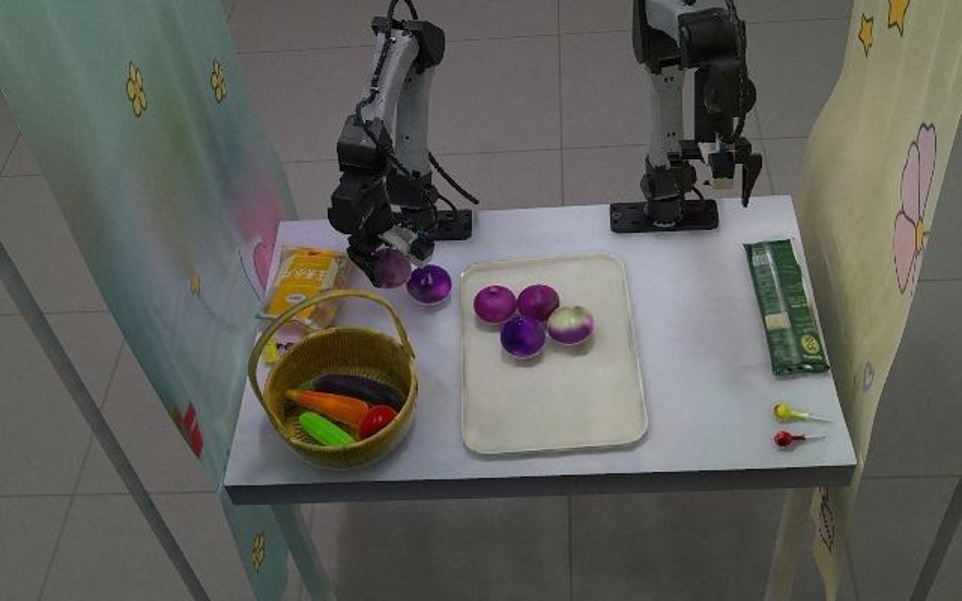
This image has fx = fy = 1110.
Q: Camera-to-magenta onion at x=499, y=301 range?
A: 6.3 feet
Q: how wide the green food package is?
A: 0.3 feet
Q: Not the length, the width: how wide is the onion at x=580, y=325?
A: 0.3 feet
